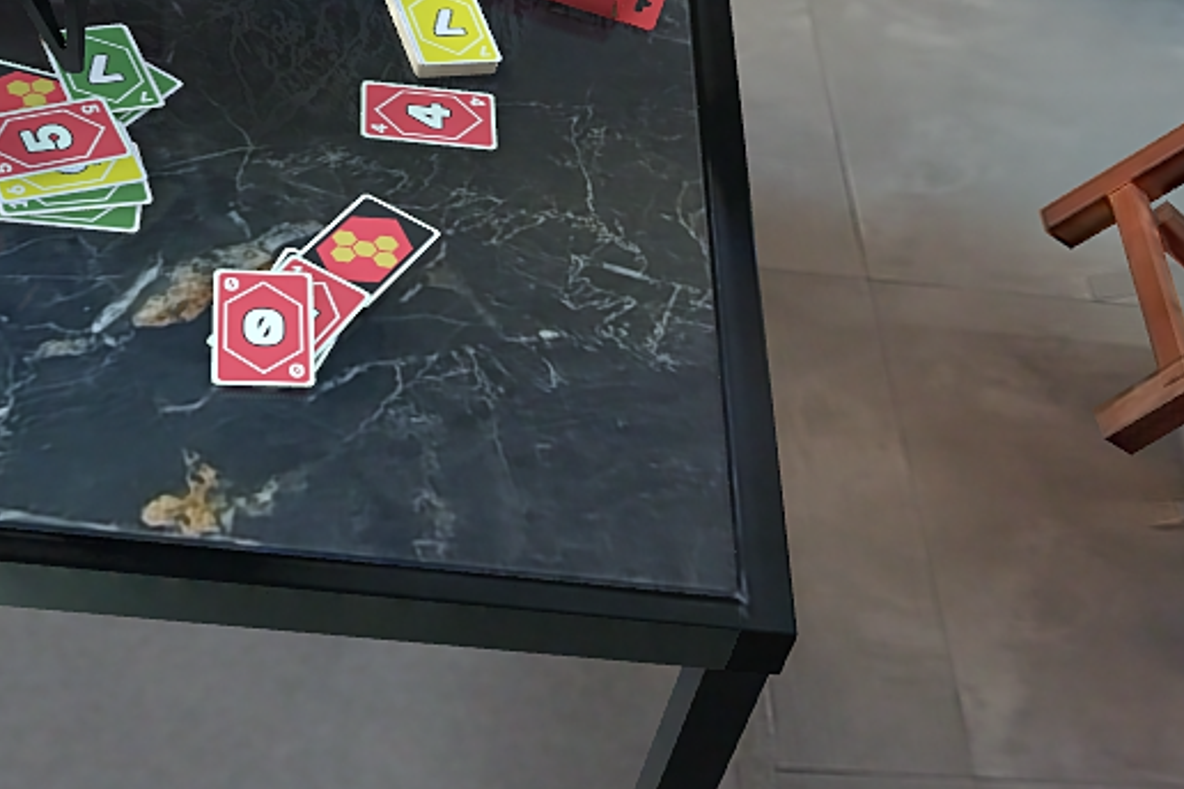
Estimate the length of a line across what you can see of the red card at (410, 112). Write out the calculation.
Real span ≈ 8.7 cm
Edges: (360, 108), (495, 121)
Span in pixels = √((495 - 360)² + (121 - 108)²) = 136 px
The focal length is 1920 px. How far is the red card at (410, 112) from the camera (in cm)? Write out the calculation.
Distance = focal length × real span / span in pixels = 1920 × 8.7 / 136 = 122.8 cm
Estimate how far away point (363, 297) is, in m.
1.12
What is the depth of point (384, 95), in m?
1.25
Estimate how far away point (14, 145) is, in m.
1.14
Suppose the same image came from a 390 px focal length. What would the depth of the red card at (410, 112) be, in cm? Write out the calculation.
Distance = focal length × real span / span in pixels = 390 × 8.7 / 136 = 24.9 cm
